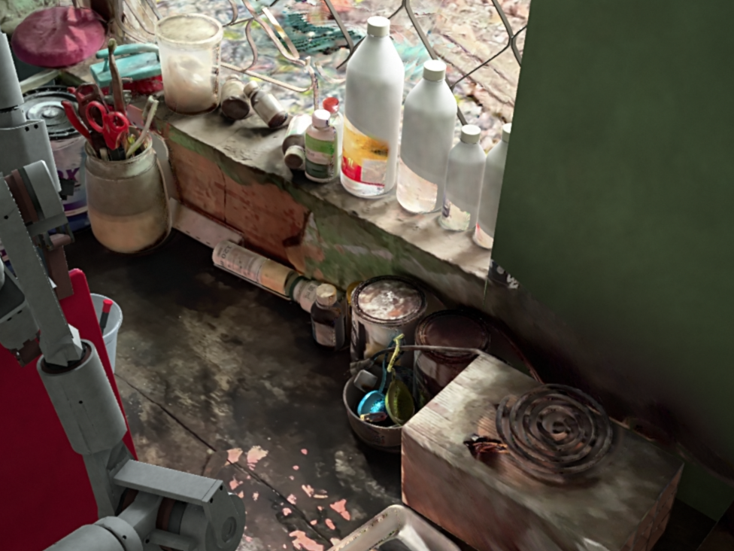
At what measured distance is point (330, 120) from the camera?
1708 mm

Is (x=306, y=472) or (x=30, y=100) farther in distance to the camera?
(x=30, y=100)

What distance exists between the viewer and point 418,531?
142.2 centimetres

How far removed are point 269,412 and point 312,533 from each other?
229 millimetres

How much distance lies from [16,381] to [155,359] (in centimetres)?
43.7

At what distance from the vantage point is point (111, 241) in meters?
1.837

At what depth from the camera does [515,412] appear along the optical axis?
1394mm

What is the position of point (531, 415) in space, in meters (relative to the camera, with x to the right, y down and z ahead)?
(0.215, 0.182, 1.405)

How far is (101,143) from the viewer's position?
5.755 feet

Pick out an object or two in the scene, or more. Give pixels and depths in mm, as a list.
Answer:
- white bottle (381, 123): 1591 mm
- heating coil (594, 437): 1362 mm
- pink round cushion (74, 32): 1934 mm

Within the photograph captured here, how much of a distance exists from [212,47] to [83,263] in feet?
1.404

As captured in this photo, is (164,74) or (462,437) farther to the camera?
(164,74)

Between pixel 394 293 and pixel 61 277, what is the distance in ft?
1.746

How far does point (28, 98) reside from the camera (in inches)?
73.27

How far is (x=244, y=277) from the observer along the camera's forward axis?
1823 millimetres

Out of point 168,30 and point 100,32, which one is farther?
point 100,32

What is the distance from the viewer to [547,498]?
1.302m

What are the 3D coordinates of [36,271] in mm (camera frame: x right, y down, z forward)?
(-276, -4, 907)
